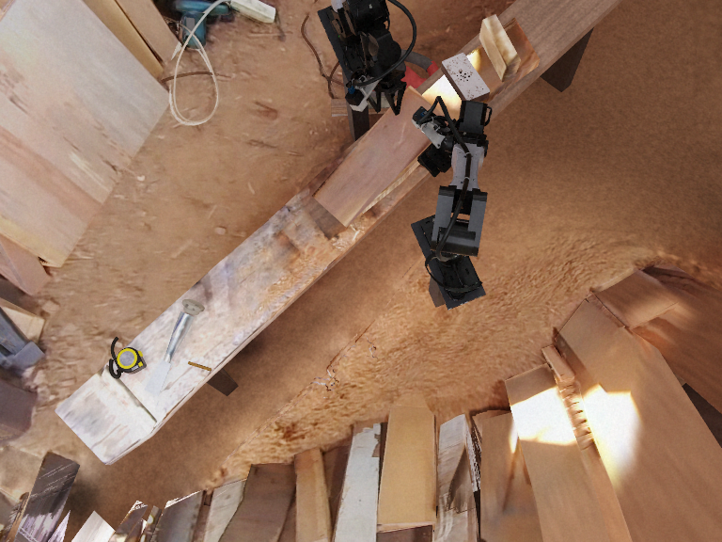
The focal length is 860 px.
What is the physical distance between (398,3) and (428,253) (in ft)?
1.851

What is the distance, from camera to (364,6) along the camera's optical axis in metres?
1.878

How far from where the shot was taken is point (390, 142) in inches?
80.66

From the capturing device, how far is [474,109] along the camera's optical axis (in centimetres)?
181.0

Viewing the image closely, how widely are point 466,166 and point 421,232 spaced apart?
0.384 meters

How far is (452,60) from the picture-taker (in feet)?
6.839

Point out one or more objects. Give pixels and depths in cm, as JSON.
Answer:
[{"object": "small wooden offcut block", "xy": [502, 60], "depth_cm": 203.0}, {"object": "white power strip", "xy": [258, 14], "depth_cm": 278.4}, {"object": "black yellow tape measure", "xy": [133, 358], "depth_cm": 194.8}, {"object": "chisel", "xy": [184, 325], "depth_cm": 196.4}, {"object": "white speckled block", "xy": [466, 81], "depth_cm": 206.8}]

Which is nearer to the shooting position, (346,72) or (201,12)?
(346,72)

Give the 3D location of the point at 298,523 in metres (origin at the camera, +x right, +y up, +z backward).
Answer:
(-0.126, -0.508, -1.726)

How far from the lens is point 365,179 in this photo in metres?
2.026

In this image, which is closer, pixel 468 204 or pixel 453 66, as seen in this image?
pixel 468 204

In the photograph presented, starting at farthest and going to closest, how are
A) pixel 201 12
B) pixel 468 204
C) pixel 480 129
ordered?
pixel 201 12, pixel 480 129, pixel 468 204

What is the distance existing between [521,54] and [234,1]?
1069 millimetres

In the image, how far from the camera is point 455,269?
1.967 meters

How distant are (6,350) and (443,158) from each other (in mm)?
1454

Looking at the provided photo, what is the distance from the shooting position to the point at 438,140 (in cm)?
191.7

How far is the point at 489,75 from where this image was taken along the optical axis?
2.109m

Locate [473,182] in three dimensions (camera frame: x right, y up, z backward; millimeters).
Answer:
(214, 169, -1632)
